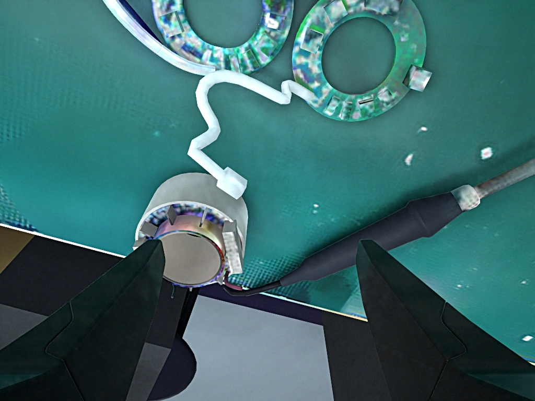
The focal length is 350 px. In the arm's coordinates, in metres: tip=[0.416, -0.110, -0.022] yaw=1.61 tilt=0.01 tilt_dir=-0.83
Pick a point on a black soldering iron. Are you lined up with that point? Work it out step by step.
Black soldering iron: at (421, 215)
Spot straight below the gripper: (264, 153)
Gap right in the image: about 0.081 m
Gap up in the image: about -0.025 m
Image right, in the arm's axes = (cos(yaw), sin(yaw)) = (cos(1.61), sin(1.61)) = (-0.039, 0.999)
Image up, in the arm's axes = (-sin(yaw), cos(yaw)) = (-0.999, -0.039)
Move = gap right * image right + gap up * image up = 0.081 * (-0.039, 0.999) + (-0.025) * (-0.999, -0.039) = (0.022, 0.082) m
Goal = tip + move = (0.416, -0.110) + (0.022, 0.082) = (0.438, -0.028) m
Distance to move = sqrt(0.022^2 + 0.082^2) = 0.085 m
Lined up (within 0.02 m)? 0.085 >= 0.02, so no
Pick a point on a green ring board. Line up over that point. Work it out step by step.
Green ring board: at (409, 18)
Spot straight below the gripper: (264, 153)
Gap right in the image: about 0.062 m
Gap up in the image: about 0.064 m
Image right, in the arm's axes = (cos(yaw), sin(yaw)) = (cos(1.61), sin(1.61)) = (-0.039, 0.999)
Image up, in the arm's axes = (-sin(yaw), cos(yaw)) = (-0.999, -0.039)
Move = gap right * image right + gap up * image up = 0.062 * (-0.039, 0.999) + 0.064 * (-0.999, -0.039) = (-0.066, 0.059) m
Goal = tip + move = (0.416, -0.110) + (-0.066, 0.059) = (0.350, -0.051) m
Distance to move = sqrt((-0.066)^2 + 0.059^2) = 0.089 m
Lined up before the move (within 0.02 m)? 0.089 >= 0.02, so no
